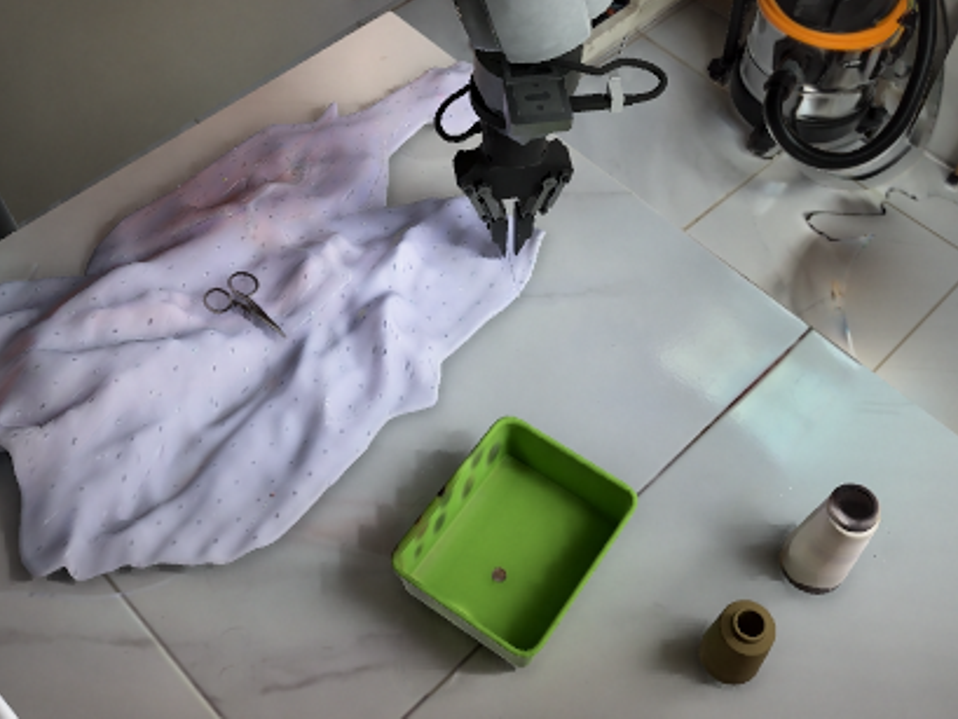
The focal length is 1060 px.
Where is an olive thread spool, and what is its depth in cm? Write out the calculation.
Pixel: (743, 656)
Edges: (709, 626), (765, 658)
Span in the image = √((765 - 709)² + (658 - 626)²) = 64 px
Physical span ≈ 4.2 cm
Depth = focal length × physical span / span in the image = 1060 × 4.2 / 64 = 69.6 cm
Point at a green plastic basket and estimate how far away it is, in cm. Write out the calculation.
Pixel: (572, 516)
Edges: (452, 621), (571, 449)
Span in the image = √((571 - 452)² + (621 - 449)²) = 209 px
Physical span ≈ 15.1 cm
Depth = focal length × physical span / span in the image = 1060 × 15.1 / 209 = 76.6 cm
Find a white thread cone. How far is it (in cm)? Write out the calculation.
Pixel: (828, 539)
Edges: (809, 515), (855, 561)
Span in the image = √((855 - 809)² + (561 - 515)²) = 65 px
Physical span ≈ 4.6 cm
Depth = focal length × physical span / span in the image = 1060 × 4.6 / 65 = 75.0 cm
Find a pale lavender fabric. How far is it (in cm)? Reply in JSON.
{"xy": [120, 460], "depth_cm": 79.7}
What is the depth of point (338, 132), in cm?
99.7
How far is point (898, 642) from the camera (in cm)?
76.7
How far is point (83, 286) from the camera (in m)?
0.87
